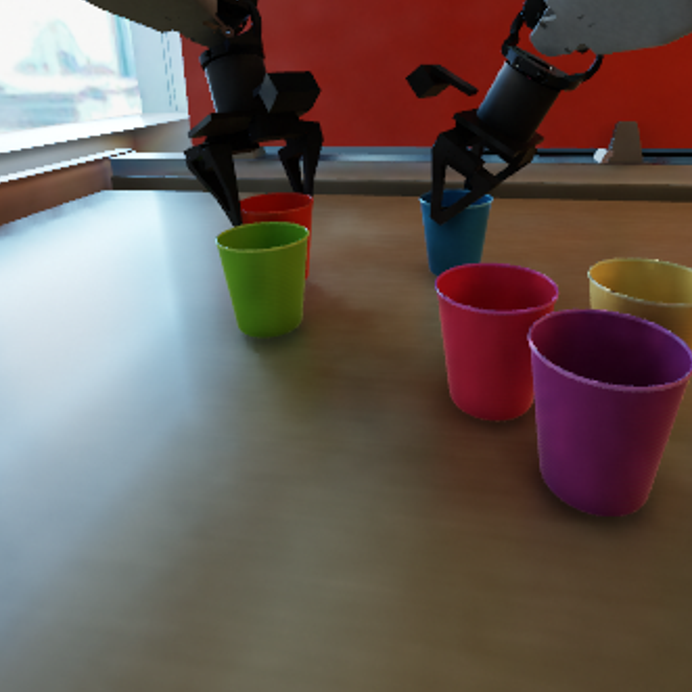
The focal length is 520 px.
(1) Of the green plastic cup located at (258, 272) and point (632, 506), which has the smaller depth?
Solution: point (632, 506)
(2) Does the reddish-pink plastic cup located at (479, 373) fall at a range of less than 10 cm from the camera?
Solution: Nope
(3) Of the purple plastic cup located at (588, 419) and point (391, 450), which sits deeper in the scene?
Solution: point (391, 450)
